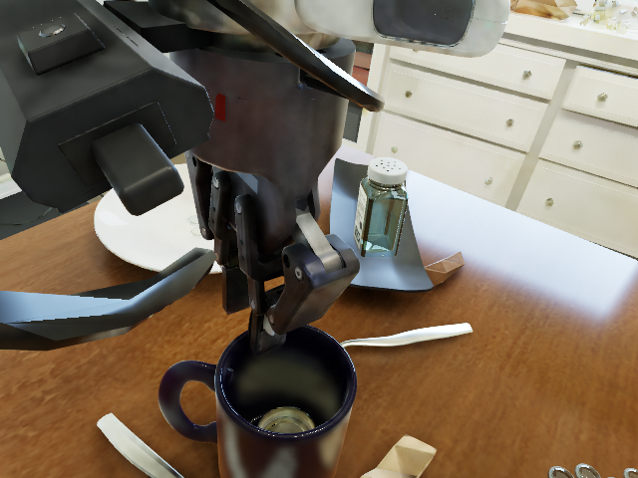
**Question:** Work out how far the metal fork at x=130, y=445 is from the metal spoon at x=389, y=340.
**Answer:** 22 centimetres.

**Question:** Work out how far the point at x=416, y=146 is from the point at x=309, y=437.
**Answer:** 198 centimetres.

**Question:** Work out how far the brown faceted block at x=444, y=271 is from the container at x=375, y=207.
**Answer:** 10 centimetres.

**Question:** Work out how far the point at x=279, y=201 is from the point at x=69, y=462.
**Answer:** 25 centimetres.

